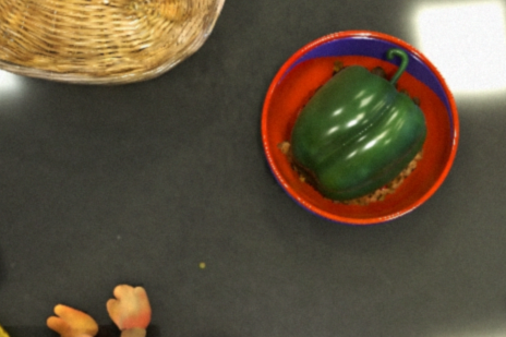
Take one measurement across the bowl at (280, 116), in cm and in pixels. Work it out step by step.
Actual size ≈ 14.0 cm
Edges: (261, 127), (459, 127)
Apparent size = 459 − 261 = 198 px
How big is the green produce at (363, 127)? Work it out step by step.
Actual size ≈ 9.2 cm
Edges: (291, 159), (416, 105)
Apparent size = √((416 − 291)² + (159 − 105)²) = 136 px
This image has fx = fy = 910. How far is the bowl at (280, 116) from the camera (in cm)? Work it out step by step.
Distance from the camera = focal length × actual size ÷ apparent size = 910 × 14.0 ÷ 198 = 64.3 cm
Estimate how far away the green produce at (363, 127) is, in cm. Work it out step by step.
Distance from the camera = focal length × actual size ÷ apparent size = 910 × 9.2 ÷ 136 = 61.6 cm
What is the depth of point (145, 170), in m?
0.675
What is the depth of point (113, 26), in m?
0.680
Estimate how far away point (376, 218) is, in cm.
63.1
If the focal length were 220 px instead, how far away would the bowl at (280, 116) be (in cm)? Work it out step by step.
Distance from the camera = focal length × actual size ÷ apparent size = 220 × 14.0 ÷ 198 = 15.6 cm
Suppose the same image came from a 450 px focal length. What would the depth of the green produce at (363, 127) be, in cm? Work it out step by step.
Distance from the camera = focal length × actual size ÷ apparent size = 450 × 9.2 ÷ 136 = 30.4 cm
